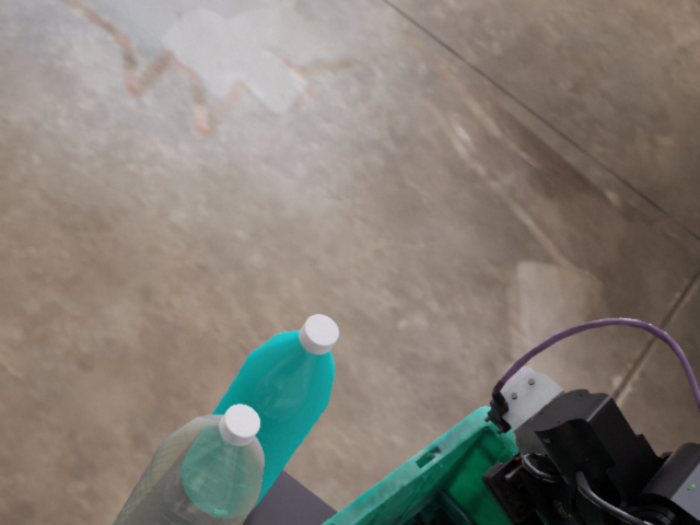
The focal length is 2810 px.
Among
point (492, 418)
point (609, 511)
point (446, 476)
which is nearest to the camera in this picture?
point (609, 511)

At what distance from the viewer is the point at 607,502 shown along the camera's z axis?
91.36 inches

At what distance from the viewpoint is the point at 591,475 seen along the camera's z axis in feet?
7.598

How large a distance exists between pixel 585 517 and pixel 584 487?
0.266 feet

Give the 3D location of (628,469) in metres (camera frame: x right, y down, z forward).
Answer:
(0.228, 0.170, 2.306)

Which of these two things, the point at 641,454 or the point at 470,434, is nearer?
the point at 641,454

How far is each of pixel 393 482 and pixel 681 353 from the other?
11.63 inches

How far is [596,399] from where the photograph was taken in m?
2.303

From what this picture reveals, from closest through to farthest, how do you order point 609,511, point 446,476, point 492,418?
point 609,511 < point 492,418 < point 446,476

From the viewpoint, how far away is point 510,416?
2397mm

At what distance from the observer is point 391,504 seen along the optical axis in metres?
2.490

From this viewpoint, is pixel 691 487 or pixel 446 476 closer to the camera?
pixel 691 487

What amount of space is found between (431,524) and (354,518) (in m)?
0.197

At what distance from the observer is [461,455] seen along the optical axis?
8.390 ft

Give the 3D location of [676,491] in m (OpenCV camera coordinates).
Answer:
(0.263, 0.184, 2.264)

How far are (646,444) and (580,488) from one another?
0.078 m

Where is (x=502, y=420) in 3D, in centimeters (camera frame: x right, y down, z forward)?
(13.0, 13.5, 240.3)

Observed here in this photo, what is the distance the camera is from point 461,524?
263.0cm

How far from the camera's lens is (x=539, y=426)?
232.2cm

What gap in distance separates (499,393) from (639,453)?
13.5 cm

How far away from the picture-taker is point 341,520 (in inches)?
95.71

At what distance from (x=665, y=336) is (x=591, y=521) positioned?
16.6 centimetres

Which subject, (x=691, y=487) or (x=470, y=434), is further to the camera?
(x=470, y=434)
